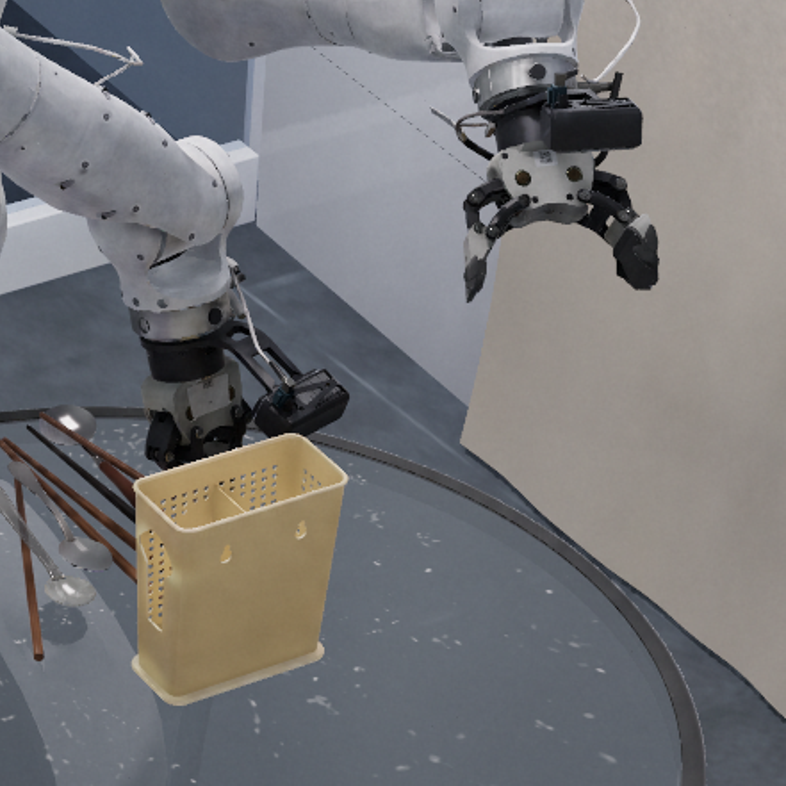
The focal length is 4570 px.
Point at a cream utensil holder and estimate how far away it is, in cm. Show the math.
Pixel: (239, 599)
Edge pixels: (238, 687), (240, 447)
Size in pixels = sqrt((240 - 238)^2 + (687 - 447)^2) = 240 px
Real size ≈ 17.5 cm
Depth = focal length * real size / size in pixels = 4570 * 17.5 / 240 = 333.2 cm
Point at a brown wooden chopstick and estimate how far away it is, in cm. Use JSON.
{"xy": [95, 533], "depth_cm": 345.2}
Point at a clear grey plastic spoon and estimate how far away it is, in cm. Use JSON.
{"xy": [79, 592], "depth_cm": 339.3}
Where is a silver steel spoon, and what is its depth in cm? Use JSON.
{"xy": [88, 549], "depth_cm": 344.2}
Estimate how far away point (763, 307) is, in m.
4.366
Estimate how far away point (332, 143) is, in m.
5.049
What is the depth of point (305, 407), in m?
3.350
